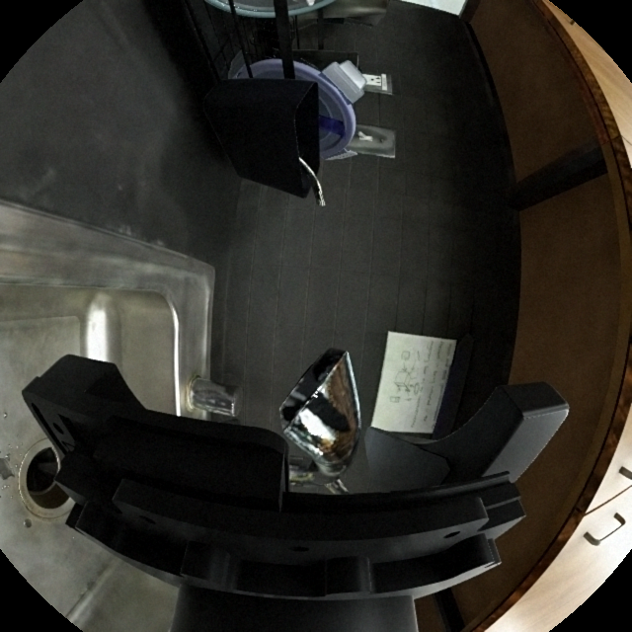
Determine whether the point at (391,513) is positioned farther from the camera than the faucet spout at (332,414). (Y/N)
N
Compute the depth of the point at (361,396) in camera coordinates. Answer in a sentence.
Seen from the camera, the point at (361,396) lies at a depth of 441 mm.
Camera distance of the point at (505,293)? Answer in a sentence.
The range from the camera to the point at (505,293) is 418 mm.
Checking: how far is the point at (233,183) from my camera right now? Answer in a sentence.
The range from the camera to the point at (233,183) is 395 mm.
Depth of the point at (318,295) from the viewer? Answer in a sentence.
The photo places the point at (318,295) at a depth of 434 mm.
